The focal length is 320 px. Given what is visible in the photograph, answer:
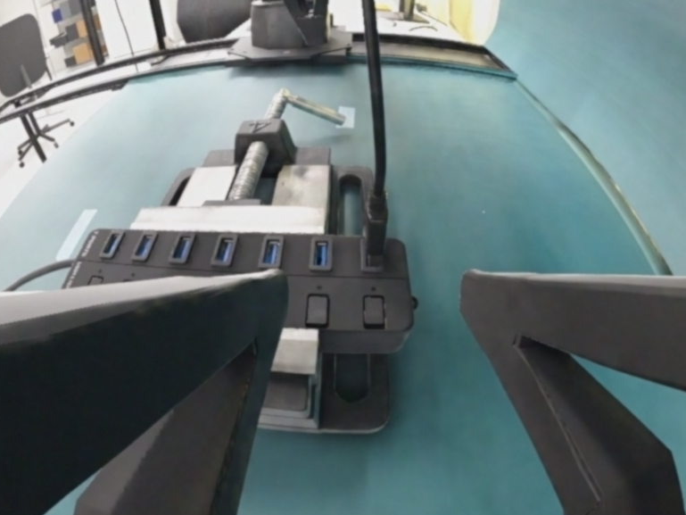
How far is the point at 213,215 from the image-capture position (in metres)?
0.148

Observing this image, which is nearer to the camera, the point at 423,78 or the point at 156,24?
the point at 423,78

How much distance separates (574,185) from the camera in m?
0.264

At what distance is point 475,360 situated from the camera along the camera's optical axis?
0.162 meters

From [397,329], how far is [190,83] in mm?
483

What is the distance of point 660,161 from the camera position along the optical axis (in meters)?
0.198

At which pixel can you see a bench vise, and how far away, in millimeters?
[314, 185], 202 millimeters

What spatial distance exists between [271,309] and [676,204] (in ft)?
1.136

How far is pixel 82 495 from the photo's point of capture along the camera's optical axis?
26 millimetres

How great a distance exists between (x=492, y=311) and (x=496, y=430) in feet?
0.381

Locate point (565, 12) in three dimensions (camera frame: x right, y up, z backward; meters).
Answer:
(0.327, 0.344, -0.294)

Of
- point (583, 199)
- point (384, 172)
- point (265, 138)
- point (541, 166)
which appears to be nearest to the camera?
point (384, 172)

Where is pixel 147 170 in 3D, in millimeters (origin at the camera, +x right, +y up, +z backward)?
(-188, 82, -265)

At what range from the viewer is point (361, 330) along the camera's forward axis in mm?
114

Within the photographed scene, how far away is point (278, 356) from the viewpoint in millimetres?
106

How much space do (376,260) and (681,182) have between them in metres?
0.309

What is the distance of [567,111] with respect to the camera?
330 millimetres

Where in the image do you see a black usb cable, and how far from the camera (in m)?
[378,207], 0.110 m

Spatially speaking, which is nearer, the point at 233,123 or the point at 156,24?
the point at 233,123
